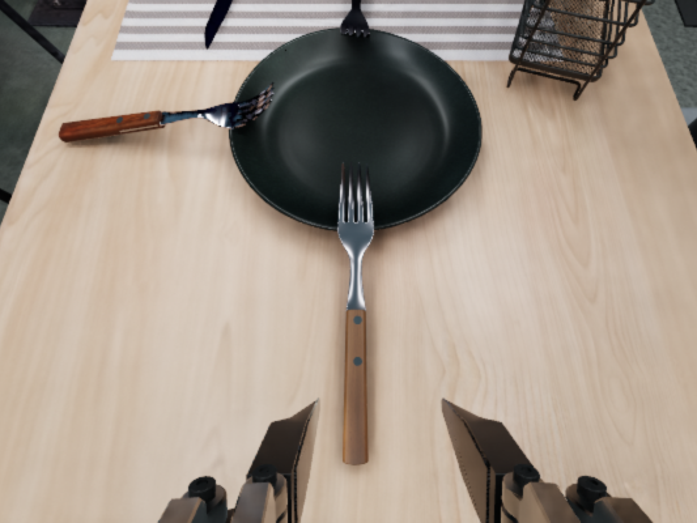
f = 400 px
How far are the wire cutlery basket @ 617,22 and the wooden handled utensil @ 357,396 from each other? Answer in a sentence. I'd say 34 cm.
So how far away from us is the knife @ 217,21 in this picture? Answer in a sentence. It's 41 cm away.
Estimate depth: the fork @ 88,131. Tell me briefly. Roughly 35 cm from the viewpoint.
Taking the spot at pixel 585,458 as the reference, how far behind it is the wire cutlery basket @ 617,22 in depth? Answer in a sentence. Depth difference is 4 cm.
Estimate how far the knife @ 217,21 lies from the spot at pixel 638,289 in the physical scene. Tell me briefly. Around 46 cm, point to point.
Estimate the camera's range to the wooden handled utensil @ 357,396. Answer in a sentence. I'd say 26 cm.
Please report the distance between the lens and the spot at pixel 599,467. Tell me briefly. Looks like 25 cm.
